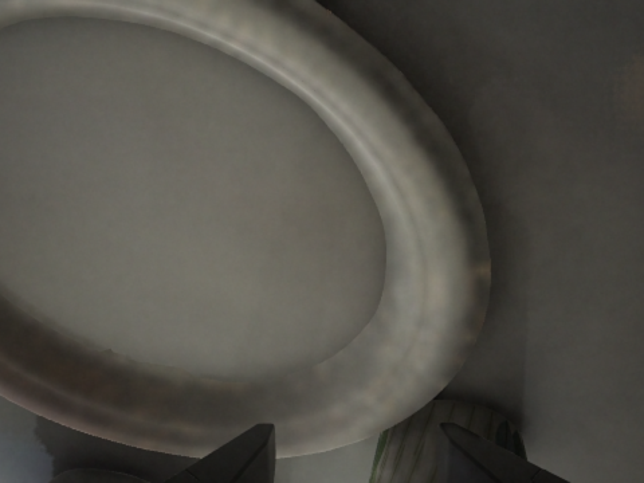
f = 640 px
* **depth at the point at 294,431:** 10.3 in
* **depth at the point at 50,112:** 7.6 in
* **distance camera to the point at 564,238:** 7.6 in
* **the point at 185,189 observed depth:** 8.1 in
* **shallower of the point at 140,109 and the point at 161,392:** The point at 140,109
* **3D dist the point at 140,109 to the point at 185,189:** 1.2 in
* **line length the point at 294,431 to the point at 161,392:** 2.4 in
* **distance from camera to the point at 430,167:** 6.4 in
